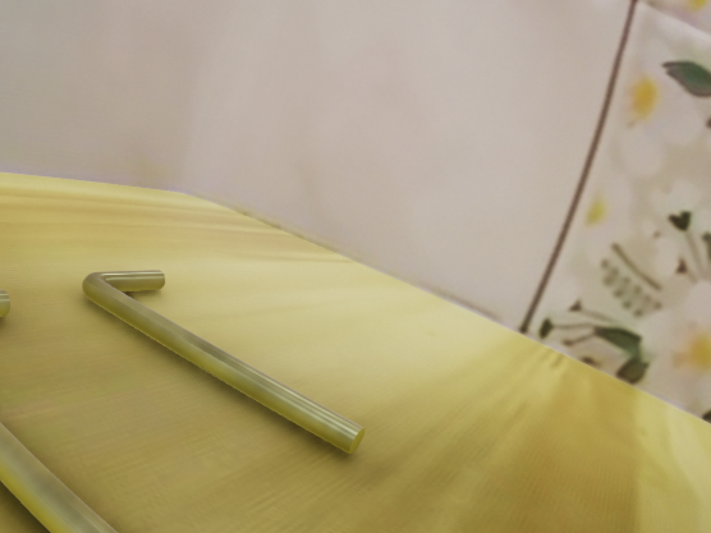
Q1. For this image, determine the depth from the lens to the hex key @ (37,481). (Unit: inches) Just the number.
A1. 2.2

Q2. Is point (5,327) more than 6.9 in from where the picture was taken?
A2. No

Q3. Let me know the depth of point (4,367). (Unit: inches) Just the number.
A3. 3.3

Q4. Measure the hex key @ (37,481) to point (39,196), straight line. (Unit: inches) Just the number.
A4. 7.5

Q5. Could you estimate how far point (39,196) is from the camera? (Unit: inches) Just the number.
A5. 8.4

